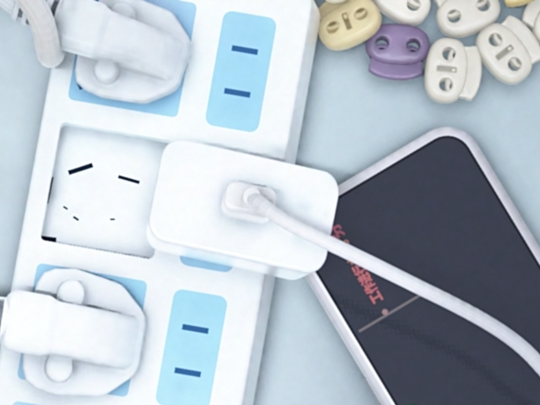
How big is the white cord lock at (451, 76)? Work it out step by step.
Real size ≈ 1.9 cm
Opposite edges: (448, 103), (457, 39)
Size in pixels = √((457 − 448)² + (103 − 39)²) = 65 px
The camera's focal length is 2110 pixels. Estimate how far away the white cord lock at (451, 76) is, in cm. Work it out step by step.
Distance = focal length × real size / size in pixels = 2110 × 1.9 / 65 = 61.7 cm
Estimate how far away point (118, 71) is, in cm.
60.6
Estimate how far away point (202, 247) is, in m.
0.562
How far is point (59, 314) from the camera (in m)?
0.589
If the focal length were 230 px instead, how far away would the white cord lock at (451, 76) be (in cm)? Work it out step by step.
Distance = focal length × real size / size in pixels = 230 × 1.9 / 65 = 6.7 cm
